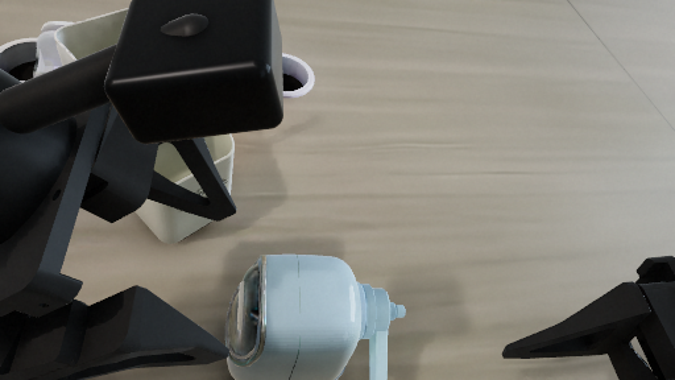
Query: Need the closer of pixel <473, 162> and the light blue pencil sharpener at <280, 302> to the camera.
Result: The light blue pencil sharpener at <280, 302>
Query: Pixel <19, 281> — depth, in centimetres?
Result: 12.9 cm
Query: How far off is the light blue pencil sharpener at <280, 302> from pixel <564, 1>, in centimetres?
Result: 73.7 cm
